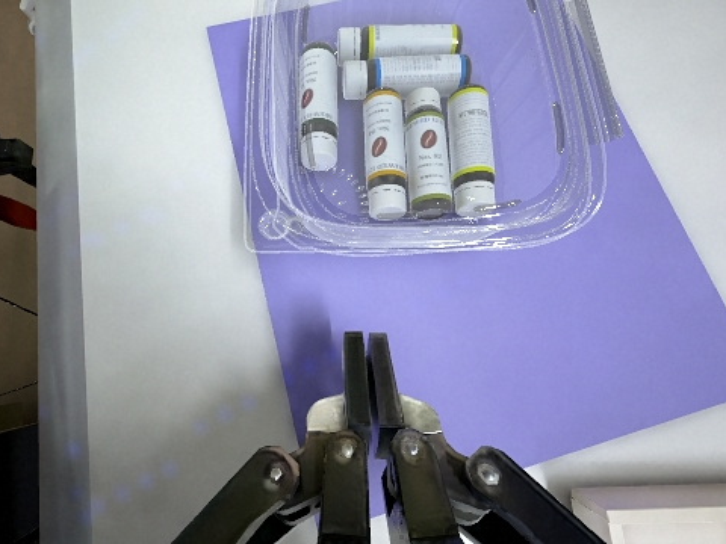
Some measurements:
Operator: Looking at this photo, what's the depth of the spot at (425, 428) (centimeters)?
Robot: 9.9cm.
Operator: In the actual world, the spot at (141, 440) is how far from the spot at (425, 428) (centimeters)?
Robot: 15.9cm.
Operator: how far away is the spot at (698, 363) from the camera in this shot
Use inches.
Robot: 8.1in.
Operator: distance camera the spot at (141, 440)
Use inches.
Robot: 6.5in.
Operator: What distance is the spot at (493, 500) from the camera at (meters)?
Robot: 0.081m.
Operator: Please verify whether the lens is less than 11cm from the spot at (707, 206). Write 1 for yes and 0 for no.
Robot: 0
